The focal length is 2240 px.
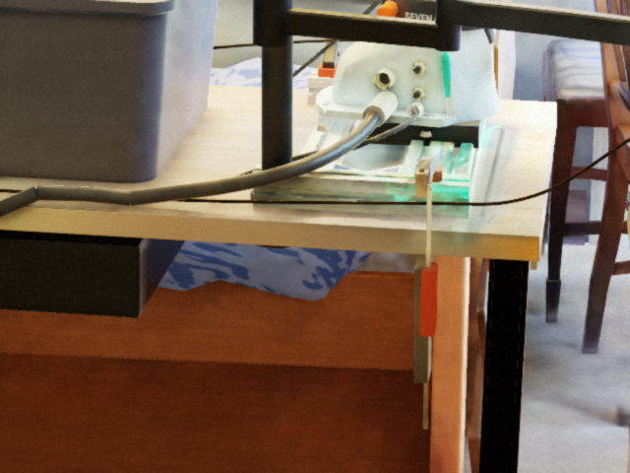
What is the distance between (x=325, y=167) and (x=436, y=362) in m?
0.815

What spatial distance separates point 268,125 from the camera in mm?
2471

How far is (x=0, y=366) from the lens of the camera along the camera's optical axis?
342.4cm

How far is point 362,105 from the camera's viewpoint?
8.704ft

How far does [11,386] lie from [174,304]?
314 millimetres

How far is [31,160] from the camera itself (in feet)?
8.398

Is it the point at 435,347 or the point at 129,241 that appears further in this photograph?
the point at 435,347

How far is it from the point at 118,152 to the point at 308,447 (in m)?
0.986

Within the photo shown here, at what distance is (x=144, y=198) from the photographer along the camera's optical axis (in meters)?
2.459

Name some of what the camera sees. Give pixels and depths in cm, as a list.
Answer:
- chair (613, 235): 421.2 cm

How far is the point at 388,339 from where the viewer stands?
129.55 inches

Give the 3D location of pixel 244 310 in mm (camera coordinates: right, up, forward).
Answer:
(-104, -110, 3301)

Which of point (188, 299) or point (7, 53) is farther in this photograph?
point (188, 299)

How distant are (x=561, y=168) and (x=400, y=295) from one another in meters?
1.155

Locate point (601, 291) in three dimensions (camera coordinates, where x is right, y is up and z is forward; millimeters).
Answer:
(545, -104, 4246)

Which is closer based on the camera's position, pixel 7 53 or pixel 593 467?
pixel 7 53

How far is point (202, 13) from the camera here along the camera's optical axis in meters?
2.755

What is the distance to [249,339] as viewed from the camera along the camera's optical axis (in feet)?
10.870
